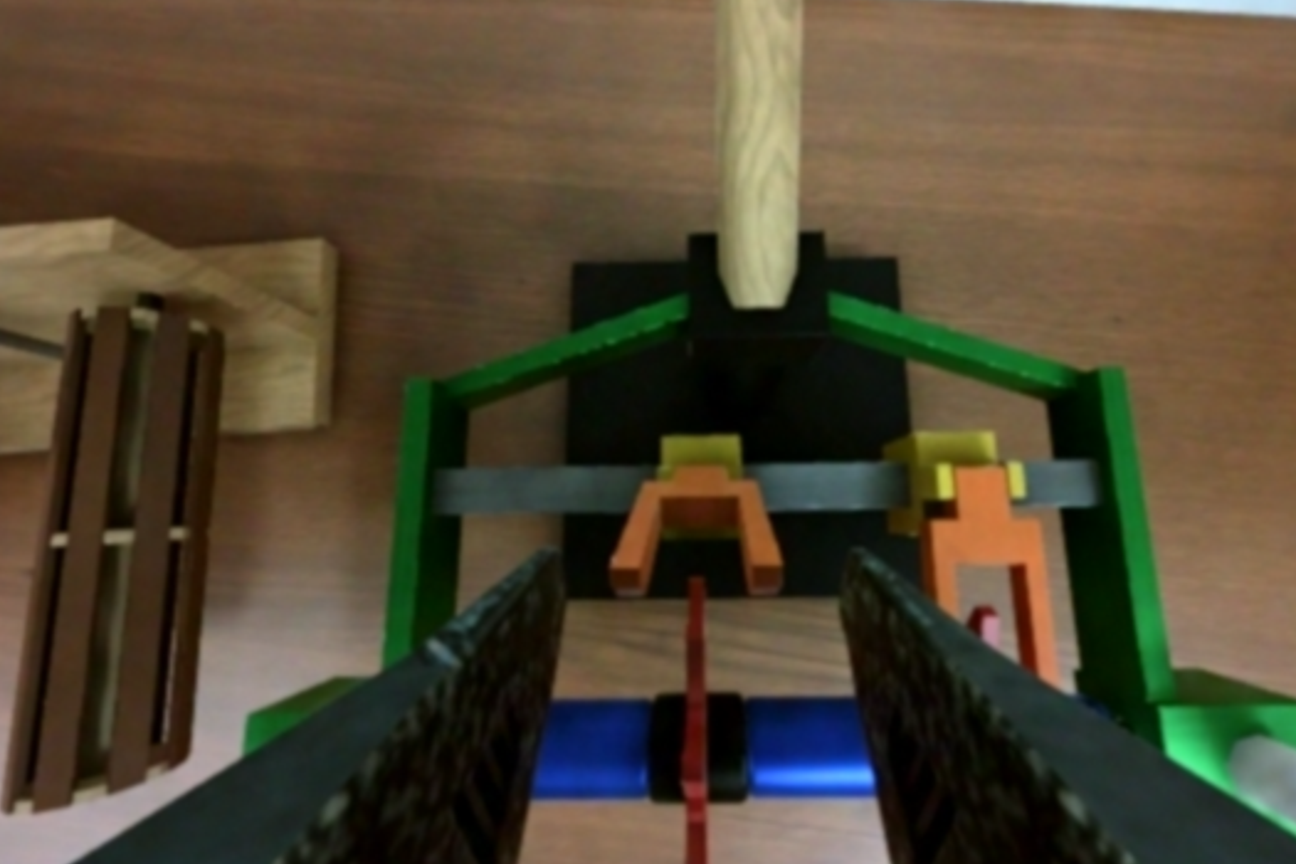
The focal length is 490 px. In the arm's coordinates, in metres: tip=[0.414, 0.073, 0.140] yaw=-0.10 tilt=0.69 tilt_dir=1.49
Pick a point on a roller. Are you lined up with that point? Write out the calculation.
Roller: at (75, 717)
Where the gripper would land if it went straight down: (707, 538)
Error right in the image ≈ -0.209 m
Error up in the image ≈ -0.054 m
Image right, in the arm's axes = (cos(yaw), sin(yaw)) = (cos(-0.10), sin(-0.10)) = (0.995, -0.100)
Image up, in the arm's axes = (-sin(yaw), cos(yaw)) = (0.100, 0.995)
Move = error right × image right + error up × image up = -0.209 × (0.995, -0.100) + (-0.054) × (0.100, 0.995) = (-0.213, -0.033) m
New position = tip + move = (0.414, 0.073) + (-0.213, -0.033) = (0.201, 0.040) m
Distance to move = √((-0.213)² + (-0.033)²) = 0.216 m
Lined up (within 0.02 m)? 0.216 ≥ 0.02, so no
